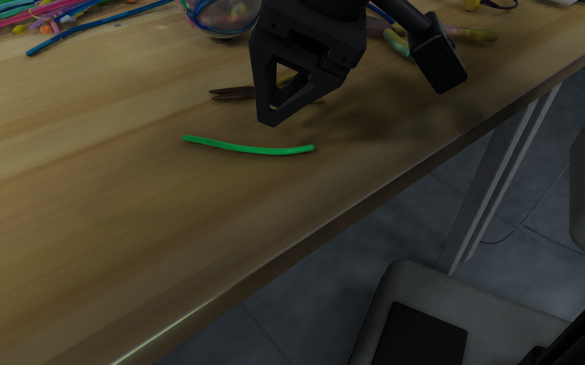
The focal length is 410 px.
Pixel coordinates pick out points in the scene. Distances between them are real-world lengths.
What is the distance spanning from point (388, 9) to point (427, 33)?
29 mm

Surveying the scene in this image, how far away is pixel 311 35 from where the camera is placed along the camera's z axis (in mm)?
236

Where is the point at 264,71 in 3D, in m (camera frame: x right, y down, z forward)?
(-0.019, -0.075, 0.279)

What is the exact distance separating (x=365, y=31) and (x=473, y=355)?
72.3cm

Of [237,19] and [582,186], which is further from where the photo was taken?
[237,19]

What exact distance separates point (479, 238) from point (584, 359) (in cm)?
61.1

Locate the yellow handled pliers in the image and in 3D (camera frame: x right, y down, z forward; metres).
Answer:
[234, 93], at (-0.061, -0.093, 0.430)

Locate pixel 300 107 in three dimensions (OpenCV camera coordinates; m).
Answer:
(0.006, -0.055, 0.303)

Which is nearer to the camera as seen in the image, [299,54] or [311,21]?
[311,21]

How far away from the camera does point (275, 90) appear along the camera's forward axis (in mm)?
336

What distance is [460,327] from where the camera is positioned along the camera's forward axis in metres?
0.811

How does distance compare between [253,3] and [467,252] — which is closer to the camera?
[253,3]

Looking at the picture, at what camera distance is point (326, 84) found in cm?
27.4

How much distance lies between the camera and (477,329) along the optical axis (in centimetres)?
80.8

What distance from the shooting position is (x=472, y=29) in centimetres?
52.9

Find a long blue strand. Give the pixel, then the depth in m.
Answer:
(40,47), 0.502 m

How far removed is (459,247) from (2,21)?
99.8 cm

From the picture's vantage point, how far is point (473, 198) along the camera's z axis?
3.024 ft

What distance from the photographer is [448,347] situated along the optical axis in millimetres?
775
